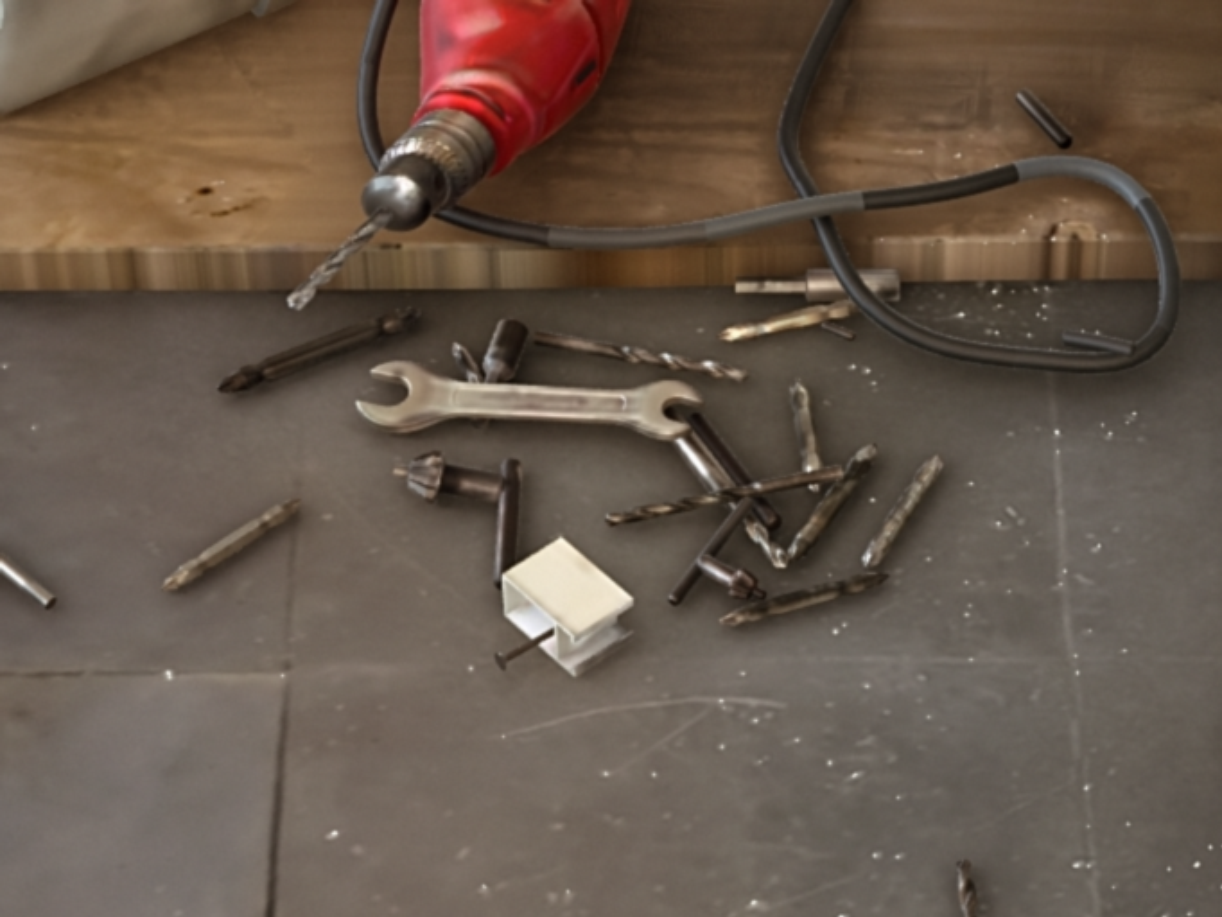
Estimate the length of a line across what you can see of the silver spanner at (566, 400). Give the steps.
Actual span ≈ 11.7 cm
Edge pixels: (407, 396), (704, 404)
Apparent span = √((704 - 407)² + (404 - 396)²) = 297 px
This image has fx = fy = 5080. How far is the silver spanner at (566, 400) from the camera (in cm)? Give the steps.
Depth = focal length × actual span / apparent span = 5080 × 11.7 / 297 = 200.1 cm
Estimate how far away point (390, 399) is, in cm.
200.9
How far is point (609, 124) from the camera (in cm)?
208.3
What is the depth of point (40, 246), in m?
2.039
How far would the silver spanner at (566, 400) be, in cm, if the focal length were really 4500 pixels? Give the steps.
Depth = focal length × actual span / apparent span = 4500 × 11.7 / 297 = 177.3 cm
